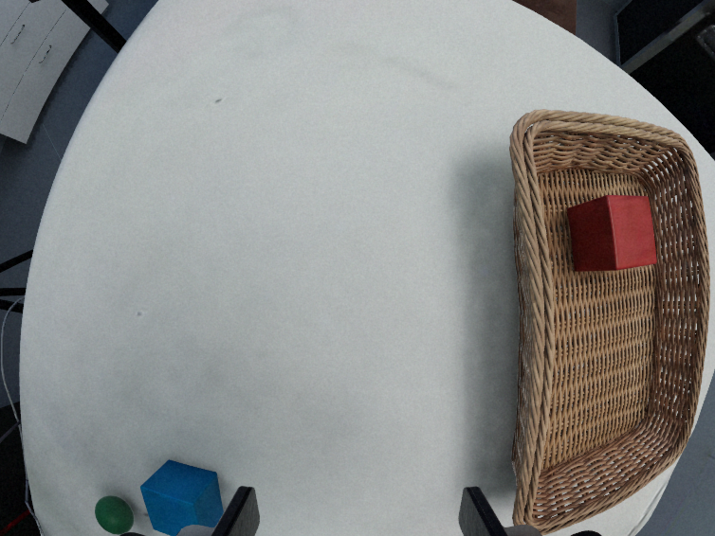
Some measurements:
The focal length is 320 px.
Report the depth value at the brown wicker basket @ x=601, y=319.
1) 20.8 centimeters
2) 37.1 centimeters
1

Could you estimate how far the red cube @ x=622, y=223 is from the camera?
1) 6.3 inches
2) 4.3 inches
1

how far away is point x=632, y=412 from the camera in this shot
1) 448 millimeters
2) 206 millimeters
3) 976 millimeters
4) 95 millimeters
2

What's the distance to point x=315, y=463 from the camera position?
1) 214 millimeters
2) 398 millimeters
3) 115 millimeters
1

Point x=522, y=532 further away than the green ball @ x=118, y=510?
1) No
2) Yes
1

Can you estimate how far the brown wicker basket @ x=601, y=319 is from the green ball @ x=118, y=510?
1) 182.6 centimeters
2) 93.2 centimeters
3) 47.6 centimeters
3

